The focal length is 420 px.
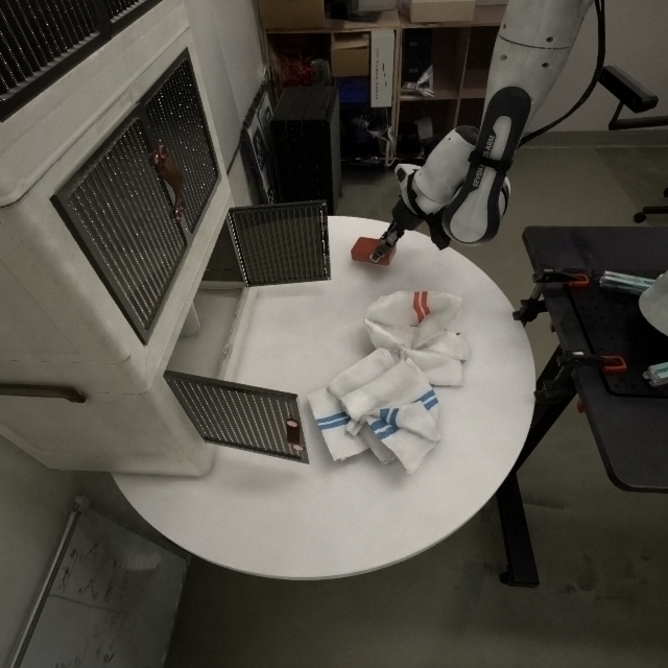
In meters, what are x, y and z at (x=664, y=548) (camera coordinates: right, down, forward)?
(1.011, 0.656, 1.274)

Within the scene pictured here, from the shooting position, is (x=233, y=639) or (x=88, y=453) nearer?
(x=88, y=453)

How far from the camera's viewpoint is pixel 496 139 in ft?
2.128

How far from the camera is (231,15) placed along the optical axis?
5.723ft

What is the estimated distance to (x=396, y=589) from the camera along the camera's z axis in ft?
4.053

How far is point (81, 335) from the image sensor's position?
429 millimetres

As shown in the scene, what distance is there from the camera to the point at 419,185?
822 millimetres

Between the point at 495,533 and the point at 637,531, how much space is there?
17.35 inches

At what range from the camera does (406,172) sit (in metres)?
0.862

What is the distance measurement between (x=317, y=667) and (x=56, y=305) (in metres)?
1.201

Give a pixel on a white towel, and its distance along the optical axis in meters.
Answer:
(414, 404), 0.693 meters

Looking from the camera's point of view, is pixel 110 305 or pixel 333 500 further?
pixel 333 500

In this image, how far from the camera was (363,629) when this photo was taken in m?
1.175

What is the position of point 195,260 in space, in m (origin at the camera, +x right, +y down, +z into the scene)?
(-0.215, -0.114, 0.648)

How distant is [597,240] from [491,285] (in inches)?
9.74

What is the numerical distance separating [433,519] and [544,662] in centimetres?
84.1

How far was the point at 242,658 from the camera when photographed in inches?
45.10

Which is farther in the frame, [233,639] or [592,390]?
[233,639]
